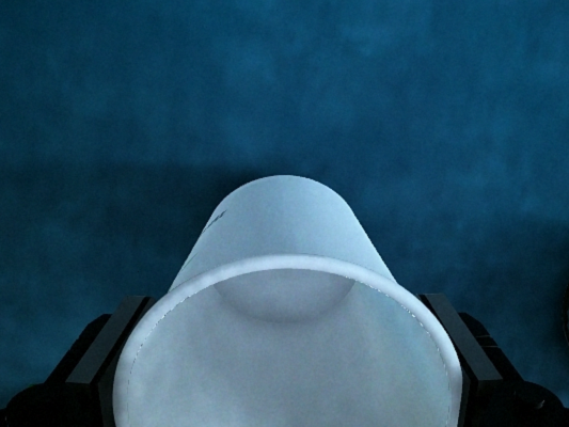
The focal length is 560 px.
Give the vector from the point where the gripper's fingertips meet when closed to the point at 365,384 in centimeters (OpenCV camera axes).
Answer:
(2.3, 1.9, 0.7)

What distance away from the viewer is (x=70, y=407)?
10.2 cm

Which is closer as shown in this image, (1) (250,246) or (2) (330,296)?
(1) (250,246)

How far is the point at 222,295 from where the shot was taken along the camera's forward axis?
0.634ft

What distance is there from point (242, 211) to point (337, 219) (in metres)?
0.025

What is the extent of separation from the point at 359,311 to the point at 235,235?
0.067m

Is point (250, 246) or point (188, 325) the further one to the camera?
point (188, 325)

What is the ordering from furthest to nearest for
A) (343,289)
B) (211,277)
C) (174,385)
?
1. (343,289)
2. (174,385)
3. (211,277)

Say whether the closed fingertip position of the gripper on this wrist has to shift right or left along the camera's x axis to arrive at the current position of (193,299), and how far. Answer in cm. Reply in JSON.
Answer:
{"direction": "left", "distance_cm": 2.8}

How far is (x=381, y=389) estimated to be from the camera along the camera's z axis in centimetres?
15.2

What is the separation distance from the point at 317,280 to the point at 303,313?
1.4cm

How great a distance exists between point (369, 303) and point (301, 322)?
3.1cm

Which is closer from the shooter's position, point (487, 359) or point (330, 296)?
point (487, 359)

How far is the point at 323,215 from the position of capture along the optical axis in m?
0.146

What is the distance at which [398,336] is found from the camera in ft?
0.497

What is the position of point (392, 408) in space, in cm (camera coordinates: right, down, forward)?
(2.7, 5.0, 14.4)

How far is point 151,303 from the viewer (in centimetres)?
14.1

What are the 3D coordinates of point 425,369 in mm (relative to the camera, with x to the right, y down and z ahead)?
(33, 37, 133)

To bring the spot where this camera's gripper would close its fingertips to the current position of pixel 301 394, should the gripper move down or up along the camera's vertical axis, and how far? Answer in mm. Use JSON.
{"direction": "down", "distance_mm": 25}

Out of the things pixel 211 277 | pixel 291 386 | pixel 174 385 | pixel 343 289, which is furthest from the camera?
pixel 343 289

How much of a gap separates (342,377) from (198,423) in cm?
4.5

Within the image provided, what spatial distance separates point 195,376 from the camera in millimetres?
156

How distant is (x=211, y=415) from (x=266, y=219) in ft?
0.186

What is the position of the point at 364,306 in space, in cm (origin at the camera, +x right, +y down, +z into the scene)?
(2.5, 3.0, 17.9)

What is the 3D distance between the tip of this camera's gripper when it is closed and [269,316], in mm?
46

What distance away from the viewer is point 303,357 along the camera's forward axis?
0.594ft

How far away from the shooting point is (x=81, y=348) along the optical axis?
127 mm
